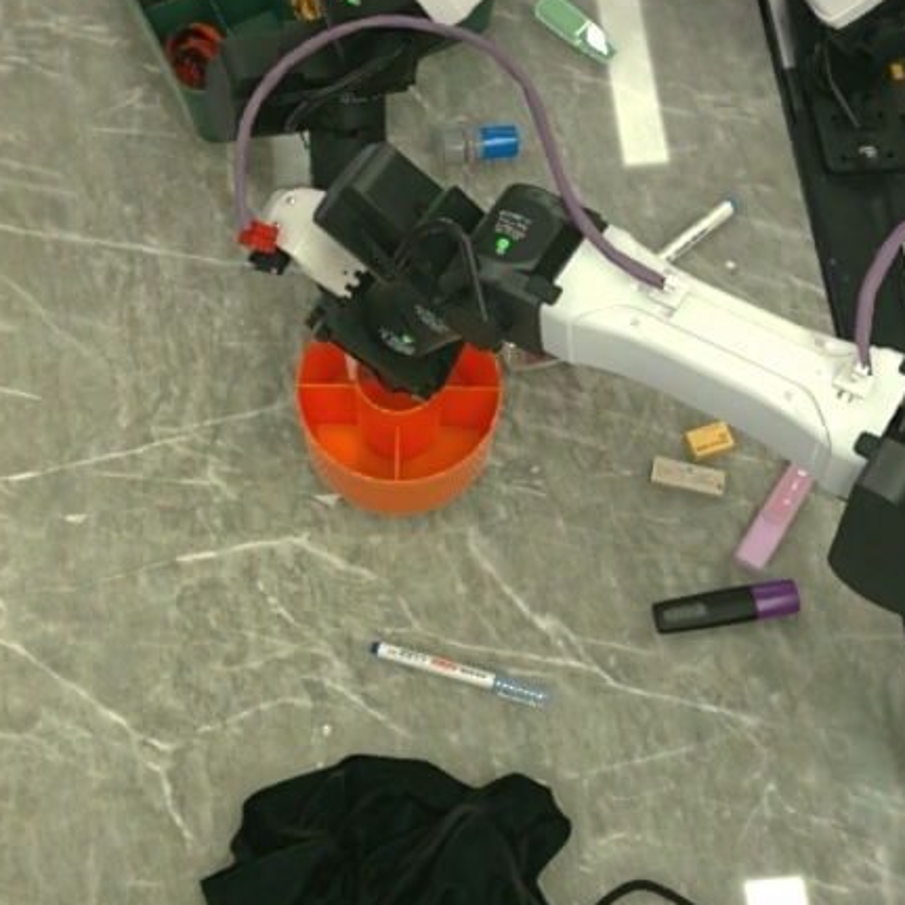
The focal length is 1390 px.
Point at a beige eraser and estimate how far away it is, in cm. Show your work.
Pixel: (691, 479)
Edge pixels: (651, 469), (724, 486)
Size in pixels = √((724 - 651)² + (486 - 469)²) = 75 px
Real size ≈ 5.6 cm
Depth = focal length × real size / size in pixels = 1390 × 5.6 / 75 = 103.8 cm
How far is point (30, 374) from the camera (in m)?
1.123
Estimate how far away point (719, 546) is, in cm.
105.1
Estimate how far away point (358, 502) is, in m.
1.042
